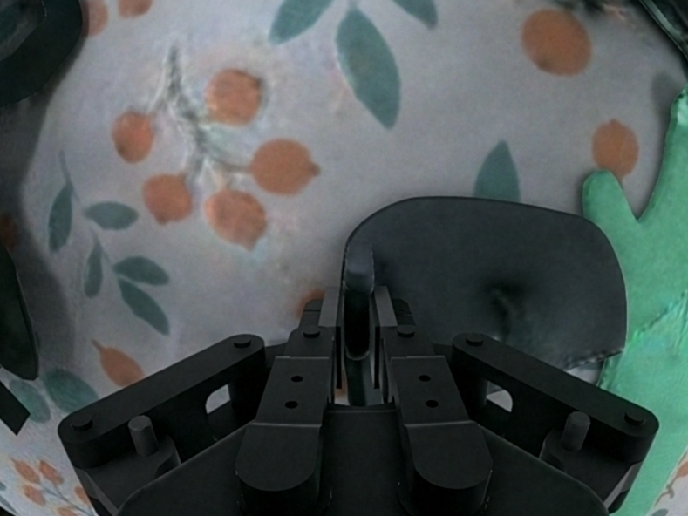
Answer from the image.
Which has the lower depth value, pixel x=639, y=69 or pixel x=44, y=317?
pixel x=639, y=69
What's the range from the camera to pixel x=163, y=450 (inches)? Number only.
3.0
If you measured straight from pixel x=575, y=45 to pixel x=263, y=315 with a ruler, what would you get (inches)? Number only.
6.4
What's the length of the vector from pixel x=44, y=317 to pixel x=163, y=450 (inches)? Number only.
5.6
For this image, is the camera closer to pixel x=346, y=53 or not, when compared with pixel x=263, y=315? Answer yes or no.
yes
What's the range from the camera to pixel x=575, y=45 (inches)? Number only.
5.1
